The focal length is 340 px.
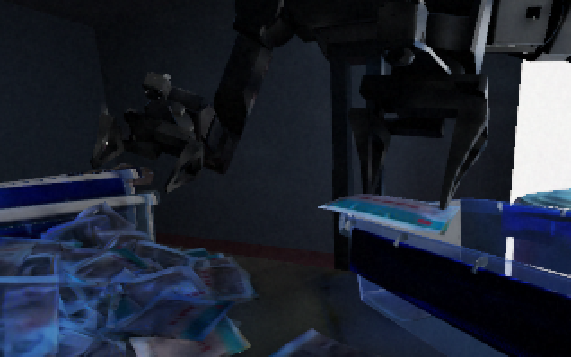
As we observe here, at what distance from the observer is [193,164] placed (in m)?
0.573

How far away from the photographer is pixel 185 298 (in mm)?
404

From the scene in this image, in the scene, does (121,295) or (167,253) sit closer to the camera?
(121,295)

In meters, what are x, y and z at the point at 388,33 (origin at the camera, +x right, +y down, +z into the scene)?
(0.068, -0.086, 0.215)

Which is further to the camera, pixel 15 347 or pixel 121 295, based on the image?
pixel 121 295

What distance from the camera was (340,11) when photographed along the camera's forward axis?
79.1 cm

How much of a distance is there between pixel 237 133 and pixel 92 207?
1.550ft

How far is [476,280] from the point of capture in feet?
0.635

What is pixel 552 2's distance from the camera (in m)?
0.366

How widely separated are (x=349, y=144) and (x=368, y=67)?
201 mm

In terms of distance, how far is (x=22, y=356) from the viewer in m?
0.263

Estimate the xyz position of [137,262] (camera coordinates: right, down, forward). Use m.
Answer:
(-0.180, 0.117, 0.460)

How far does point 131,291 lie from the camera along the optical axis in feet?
1.346

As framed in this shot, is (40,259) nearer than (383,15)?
No

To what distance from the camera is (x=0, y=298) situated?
294 mm

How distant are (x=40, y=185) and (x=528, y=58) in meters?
0.664

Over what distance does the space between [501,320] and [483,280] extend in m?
0.026
